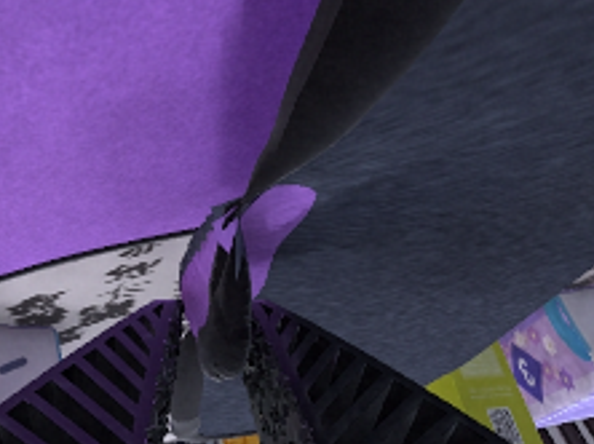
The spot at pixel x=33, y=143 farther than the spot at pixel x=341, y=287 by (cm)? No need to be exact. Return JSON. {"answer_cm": 6}
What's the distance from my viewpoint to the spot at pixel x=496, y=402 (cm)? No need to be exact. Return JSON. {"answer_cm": 39}
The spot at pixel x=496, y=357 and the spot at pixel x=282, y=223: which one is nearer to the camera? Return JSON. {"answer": "spot at pixel x=282, y=223"}
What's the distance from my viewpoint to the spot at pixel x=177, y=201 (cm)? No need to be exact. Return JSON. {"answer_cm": 24}
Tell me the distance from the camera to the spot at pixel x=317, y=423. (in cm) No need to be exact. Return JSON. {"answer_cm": 8}
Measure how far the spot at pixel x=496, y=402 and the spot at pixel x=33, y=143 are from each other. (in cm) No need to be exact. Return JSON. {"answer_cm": 29}
